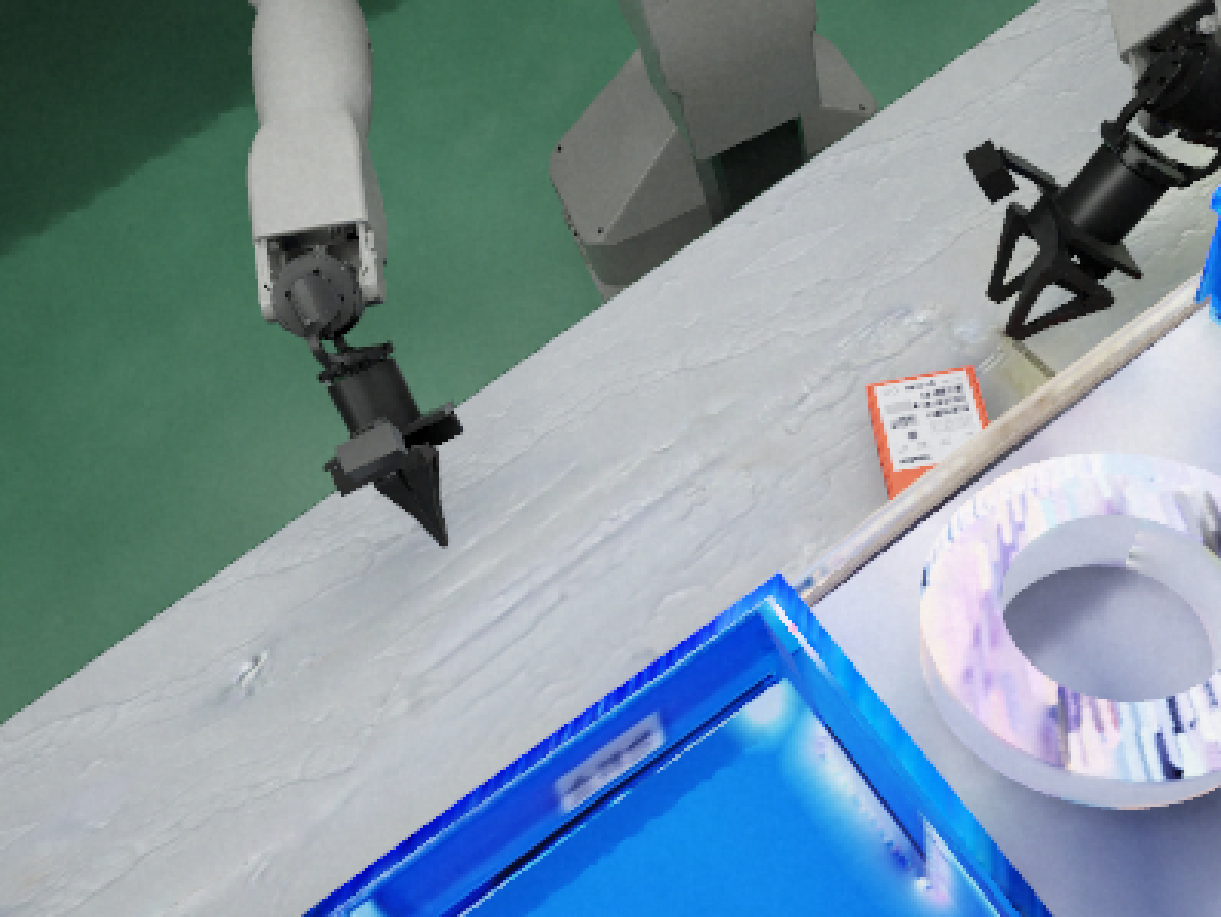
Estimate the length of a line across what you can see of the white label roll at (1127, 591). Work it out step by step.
Physical size ≈ 14.0 cm
Edges: (1127, 453), (1127, 808)
Apparent size = 808 − 453 = 355 px
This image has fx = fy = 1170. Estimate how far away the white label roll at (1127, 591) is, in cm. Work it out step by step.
Distance from the camera = focal length × physical size / apparent size = 1170 × 14.0 / 355 = 46.1 cm
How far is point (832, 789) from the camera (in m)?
0.502
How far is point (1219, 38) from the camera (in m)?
0.867
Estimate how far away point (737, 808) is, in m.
0.506
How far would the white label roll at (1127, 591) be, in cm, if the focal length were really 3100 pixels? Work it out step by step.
Distance from the camera = focal length × physical size / apparent size = 3100 × 14.0 / 355 = 122.3 cm
